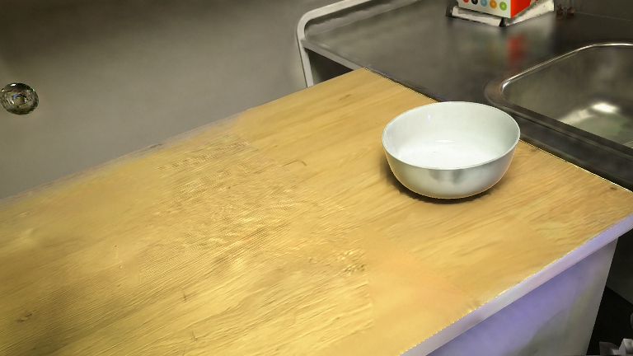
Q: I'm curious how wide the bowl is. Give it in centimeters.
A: I'd put it at 15.8 centimetres.
